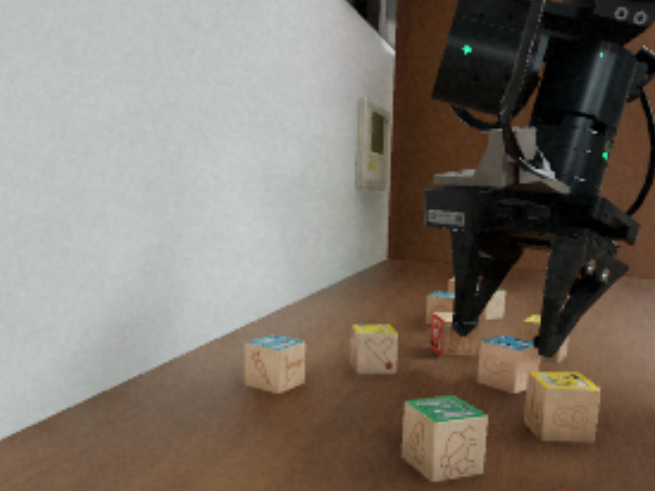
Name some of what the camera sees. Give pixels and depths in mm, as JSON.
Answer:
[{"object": "wooden block", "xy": [575, 401], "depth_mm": 312}]

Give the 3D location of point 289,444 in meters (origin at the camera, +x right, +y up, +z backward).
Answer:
(-0.020, -0.103, -0.300)

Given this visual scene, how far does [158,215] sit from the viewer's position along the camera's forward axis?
16.65 inches

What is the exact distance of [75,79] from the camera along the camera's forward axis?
343 mm

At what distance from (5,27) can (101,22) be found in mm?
73

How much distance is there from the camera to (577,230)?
361 mm

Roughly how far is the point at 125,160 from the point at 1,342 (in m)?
0.140

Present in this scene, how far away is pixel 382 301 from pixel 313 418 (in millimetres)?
379

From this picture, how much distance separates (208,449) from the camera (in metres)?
0.292

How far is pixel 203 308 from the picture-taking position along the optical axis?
0.488 meters

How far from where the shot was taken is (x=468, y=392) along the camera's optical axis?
391mm

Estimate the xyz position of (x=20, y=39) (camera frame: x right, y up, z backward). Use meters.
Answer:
(-0.151, 0.099, -0.306)

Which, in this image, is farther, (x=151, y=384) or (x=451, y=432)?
(x=151, y=384)

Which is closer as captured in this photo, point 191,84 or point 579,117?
point 579,117

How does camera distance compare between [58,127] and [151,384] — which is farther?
[151,384]

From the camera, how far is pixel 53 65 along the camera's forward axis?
12.89 inches

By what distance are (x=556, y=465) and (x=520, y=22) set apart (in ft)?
0.922

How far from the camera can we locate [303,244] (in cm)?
70.7
